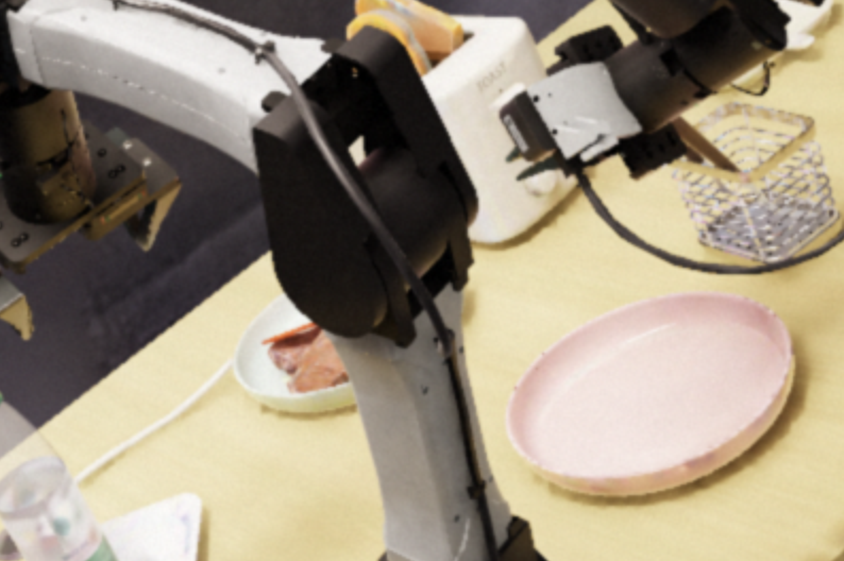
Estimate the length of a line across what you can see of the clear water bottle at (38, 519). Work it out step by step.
Actual size ≈ 6.2 cm
Edge pixels: (10, 536), (82, 495)
Apparent size = √((82 - 10)² + (536 - 495)²) = 83 px
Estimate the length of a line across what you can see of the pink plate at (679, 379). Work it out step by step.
Actual size ≈ 20.8 cm
Edge pixels: (512, 441), (792, 348)
Apparent size = √((792 - 512)² + (441 - 348)²) = 295 px
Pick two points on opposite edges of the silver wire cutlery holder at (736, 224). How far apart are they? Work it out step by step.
Actual size ≈ 10.8 cm
Edge pixels: (685, 201), (822, 163)
Apparent size = √((822 - 685)² + (201 - 163)²) = 142 px
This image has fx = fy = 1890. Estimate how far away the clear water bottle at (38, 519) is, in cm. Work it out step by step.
Depth = focal length · actual size / apparent size = 1890 · 6.2 / 83 = 141.2 cm
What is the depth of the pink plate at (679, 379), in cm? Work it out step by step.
Depth = focal length · actual size / apparent size = 1890 · 20.8 / 295 = 133.3 cm
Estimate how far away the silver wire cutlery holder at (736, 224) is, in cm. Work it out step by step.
Depth = focal length · actual size / apparent size = 1890 · 10.8 / 142 = 143.7 cm
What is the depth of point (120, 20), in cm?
96.9
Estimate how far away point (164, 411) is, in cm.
169.3
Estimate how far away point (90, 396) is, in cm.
178.0
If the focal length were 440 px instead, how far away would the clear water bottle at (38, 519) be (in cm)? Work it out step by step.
Depth = focal length · actual size / apparent size = 440 · 6.2 / 83 = 32.9 cm
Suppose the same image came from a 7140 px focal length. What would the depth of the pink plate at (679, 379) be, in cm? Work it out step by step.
Depth = focal length · actual size / apparent size = 7140 · 20.8 / 295 = 503.4 cm
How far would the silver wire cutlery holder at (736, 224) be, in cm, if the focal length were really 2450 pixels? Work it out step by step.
Depth = focal length · actual size / apparent size = 2450 · 10.8 / 142 = 186.3 cm
